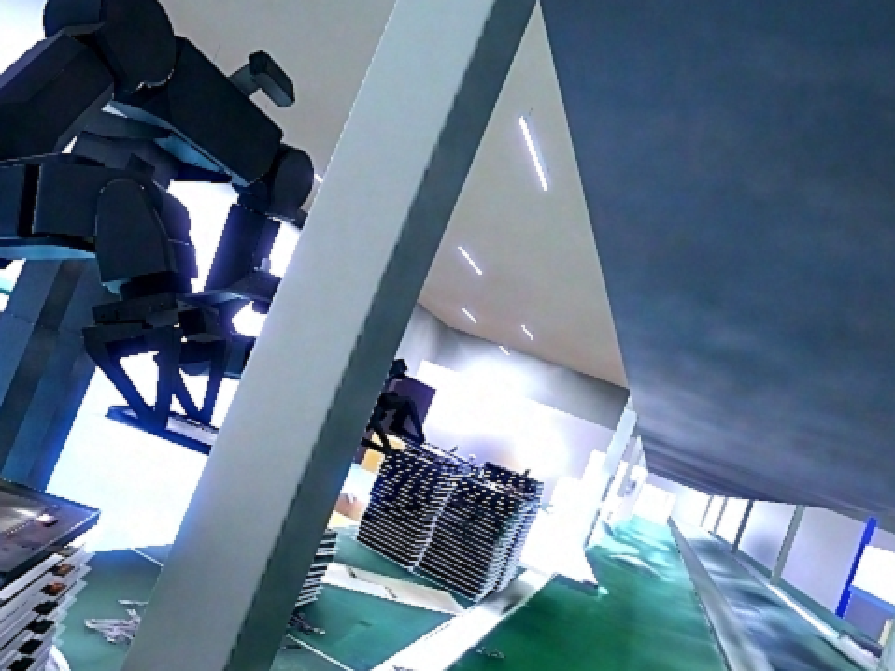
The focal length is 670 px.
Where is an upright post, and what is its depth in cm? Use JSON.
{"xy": [322, 384], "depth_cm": 30.3}
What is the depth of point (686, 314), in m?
0.844
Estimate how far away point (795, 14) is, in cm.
29.8
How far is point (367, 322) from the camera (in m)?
0.304
